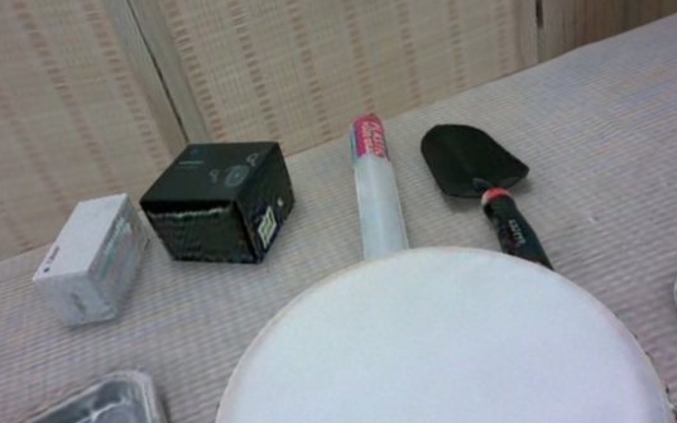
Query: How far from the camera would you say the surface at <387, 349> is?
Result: Roughly 30 cm from the viewpoint.
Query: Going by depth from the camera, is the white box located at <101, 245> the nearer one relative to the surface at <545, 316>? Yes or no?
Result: no
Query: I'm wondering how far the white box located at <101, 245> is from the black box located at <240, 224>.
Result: Looks like 13 cm.
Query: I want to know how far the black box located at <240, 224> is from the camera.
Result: Roughly 56 cm.
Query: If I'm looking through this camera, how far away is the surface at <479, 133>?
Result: Roughly 67 cm.
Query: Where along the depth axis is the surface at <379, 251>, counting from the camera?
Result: Approximately 50 cm.
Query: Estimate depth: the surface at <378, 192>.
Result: Approximately 57 cm.
